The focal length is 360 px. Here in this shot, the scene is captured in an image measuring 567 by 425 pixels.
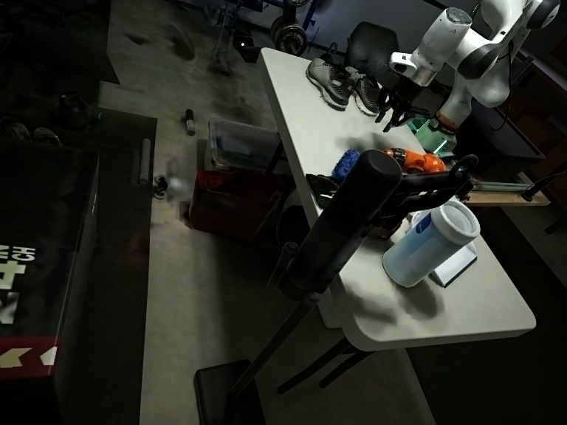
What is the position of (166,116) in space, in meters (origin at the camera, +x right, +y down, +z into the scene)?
(-0.752, -0.619, 2.319)

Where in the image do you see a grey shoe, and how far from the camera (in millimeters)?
(339, 94), 1311 millimeters

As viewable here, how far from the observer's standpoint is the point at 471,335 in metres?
0.868

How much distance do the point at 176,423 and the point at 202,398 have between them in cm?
11.4

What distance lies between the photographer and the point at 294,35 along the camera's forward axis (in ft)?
5.638

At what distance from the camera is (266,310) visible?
1.693 metres

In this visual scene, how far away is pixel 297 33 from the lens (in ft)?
5.634

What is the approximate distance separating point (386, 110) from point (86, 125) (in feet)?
5.459

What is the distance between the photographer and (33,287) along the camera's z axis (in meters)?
0.904

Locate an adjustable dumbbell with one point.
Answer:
[292,40]

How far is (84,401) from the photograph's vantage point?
3.928 feet

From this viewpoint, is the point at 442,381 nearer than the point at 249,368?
No

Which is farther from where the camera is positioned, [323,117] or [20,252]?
[323,117]

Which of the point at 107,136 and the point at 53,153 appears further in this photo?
the point at 107,136

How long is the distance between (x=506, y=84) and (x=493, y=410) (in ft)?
5.123

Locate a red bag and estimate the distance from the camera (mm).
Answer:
(243,215), 1743 mm

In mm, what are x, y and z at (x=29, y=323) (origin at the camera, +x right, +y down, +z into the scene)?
(-600, 262, 851)

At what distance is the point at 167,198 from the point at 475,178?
154.4 centimetres

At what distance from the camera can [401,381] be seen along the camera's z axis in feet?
5.666

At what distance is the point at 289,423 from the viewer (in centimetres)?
141.0
